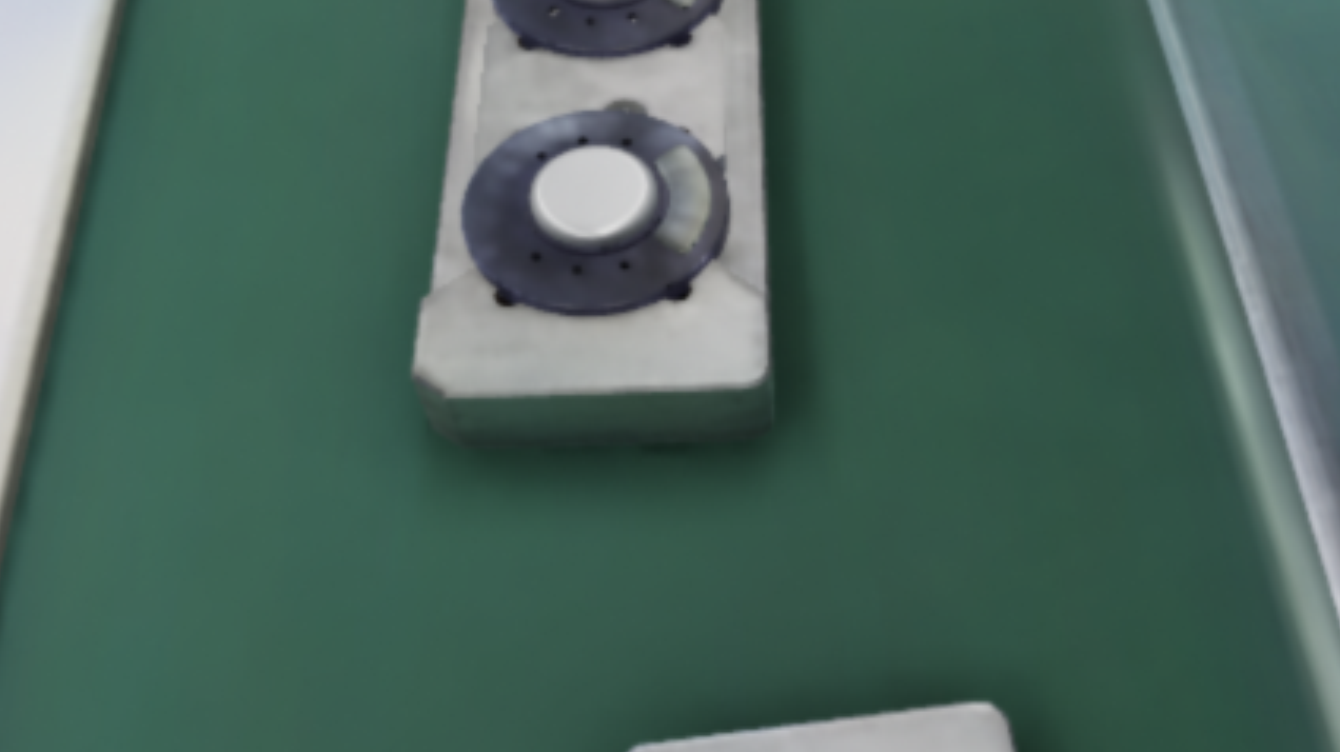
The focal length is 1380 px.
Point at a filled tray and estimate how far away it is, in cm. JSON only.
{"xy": [488, 374], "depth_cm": 18.0}
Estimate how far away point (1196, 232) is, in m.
0.212
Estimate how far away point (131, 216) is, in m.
0.209
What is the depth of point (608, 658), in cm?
17.4
